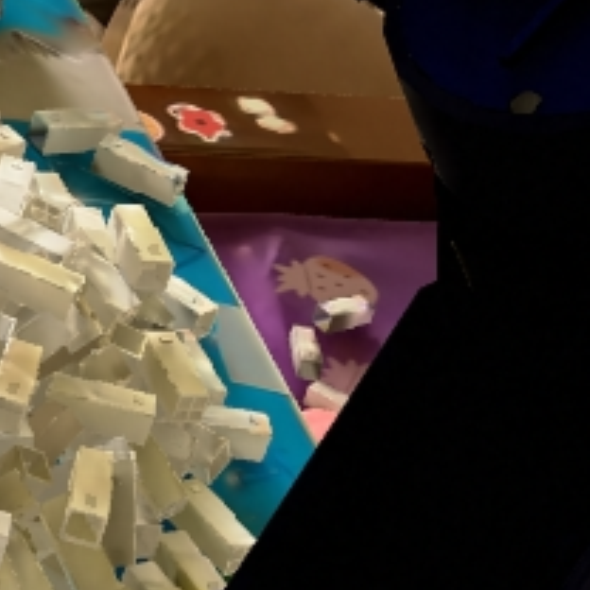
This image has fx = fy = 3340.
The spot at pixel 585,398 or the spot at pixel 168,287: which one is nearer the camera?
Answer: the spot at pixel 585,398
how far is the spot at pixel 168,287 from the spot at pixel 585,506 in real life
Measure in cm.
Answer: 55.1 centimetres
What's the depth of the spot at pixel 585,506 in this frame in cm?
Answer: 36.2 centimetres
The spot at pixel 313,208 vs the spot at pixel 415,565: is the first one nearer the camera? Return a boolean.
Answer: false
distance the spot at pixel 585,398 and the spot at pixel 517,336
Measure in cm.
Answer: 1.1 centimetres
From this vantage point, how far off is the spot at pixel 205,387 in cm?
Answer: 87.5 centimetres
How far is the spot at pixel 517,336 from me, looking through this camera in cm?
Answer: 37.5 centimetres
Estimate the real-world distance between the spot at pixel 205,387 and the spot at pixel 415,565. Measure in cm.
Answer: 51.0 centimetres
